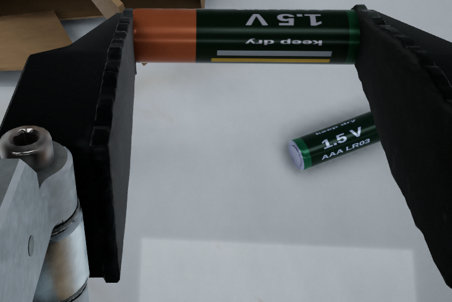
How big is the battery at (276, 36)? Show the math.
Real span: about 4.1 cm
Endpoints: (133, 35), (360, 37)
Apparent span = sqrt((360 - 133)^2 + (37 - 35)^2) = 227 px
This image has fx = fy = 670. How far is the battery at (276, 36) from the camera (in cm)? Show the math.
Depth = focal length * real span / apparent span = 670 * 4.1 / 227 = 12.1 cm
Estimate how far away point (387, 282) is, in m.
0.206
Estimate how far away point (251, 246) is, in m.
0.207
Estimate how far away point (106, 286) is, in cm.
20.1
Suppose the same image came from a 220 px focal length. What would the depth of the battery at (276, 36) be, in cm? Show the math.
Depth = focal length * real span / apparent span = 220 * 4.1 / 227 = 4.0 cm
